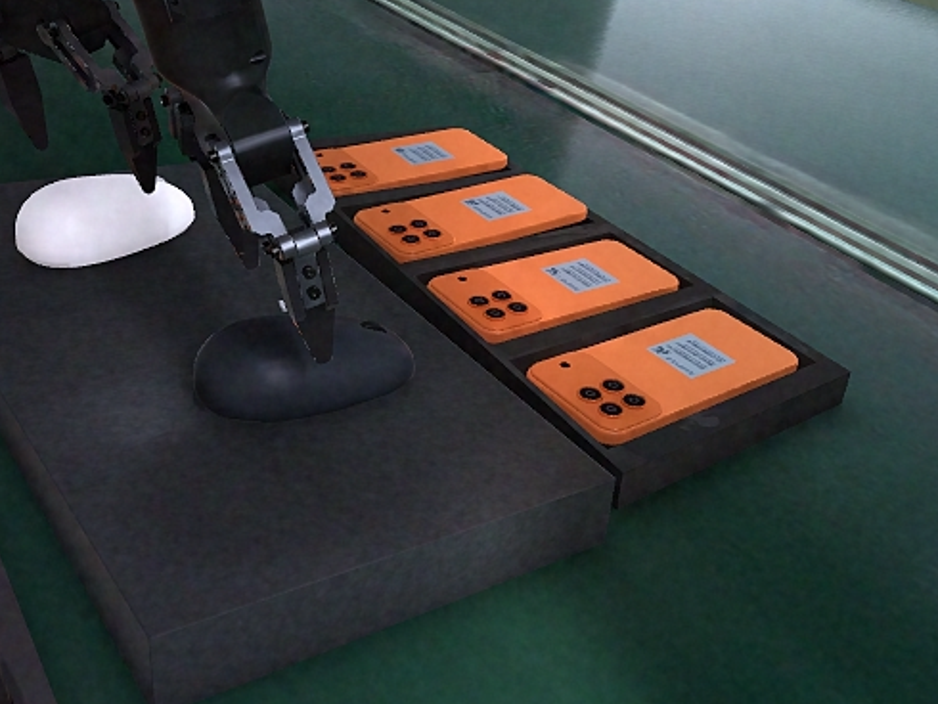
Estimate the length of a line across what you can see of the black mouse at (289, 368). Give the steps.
True span ≈ 10.9 cm
Endpoints: (193, 368), (415, 368)
Span in the image = 415 - 193 = 222 px
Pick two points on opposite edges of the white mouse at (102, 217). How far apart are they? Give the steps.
True span ≈ 10.8 cm
Endpoints: (15, 232), (191, 203)
Span in the image = √((191 - 15)² + (232 - 203)²) = 178 px
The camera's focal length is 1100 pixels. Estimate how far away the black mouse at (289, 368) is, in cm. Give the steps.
Distance from the camera = focal length × true span / span in the image = 1100 × 10.9 / 222 = 54.0 cm
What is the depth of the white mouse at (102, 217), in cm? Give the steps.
Distance from the camera = focal length × true span / span in the image = 1100 × 10.8 / 178 = 66.7 cm
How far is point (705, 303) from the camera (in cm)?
72.2
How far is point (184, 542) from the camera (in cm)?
44.3
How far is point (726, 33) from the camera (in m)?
1.457
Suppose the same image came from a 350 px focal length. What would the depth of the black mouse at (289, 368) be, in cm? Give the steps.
Distance from the camera = focal length × true span / span in the image = 350 × 10.9 / 222 = 17.2 cm
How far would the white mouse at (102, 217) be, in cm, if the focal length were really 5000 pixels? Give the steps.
Distance from the camera = focal length × true span / span in the image = 5000 × 10.8 / 178 = 303.4 cm
